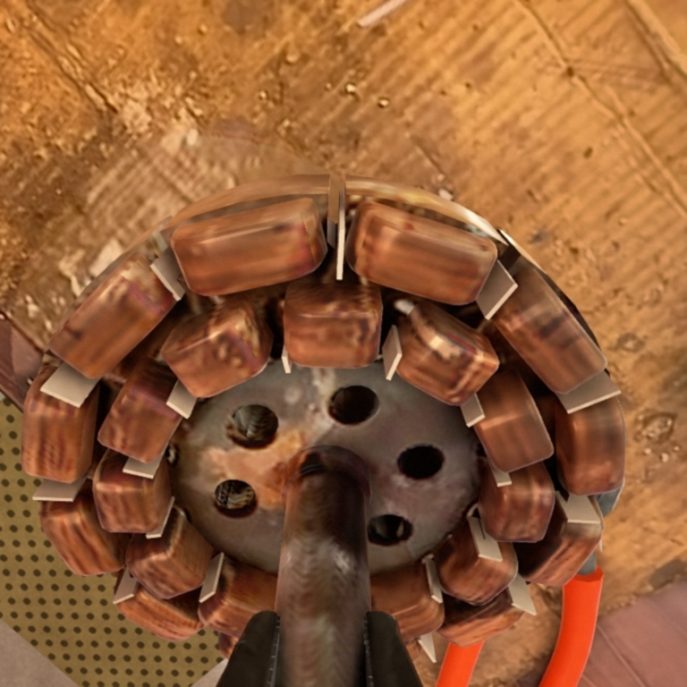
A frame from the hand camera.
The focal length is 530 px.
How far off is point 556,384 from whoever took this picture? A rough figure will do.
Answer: Approx. 10 centimeters.
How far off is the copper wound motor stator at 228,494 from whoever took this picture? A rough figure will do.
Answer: Approx. 13 centimeters.
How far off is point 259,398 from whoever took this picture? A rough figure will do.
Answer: Approx. 11 centimeters.
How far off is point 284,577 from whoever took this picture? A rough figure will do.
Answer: Approx. 9 centimeters.
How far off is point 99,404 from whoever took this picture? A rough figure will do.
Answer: Approx. 11 centimeters.
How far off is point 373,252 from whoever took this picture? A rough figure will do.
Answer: Approx. 9 centimeters.
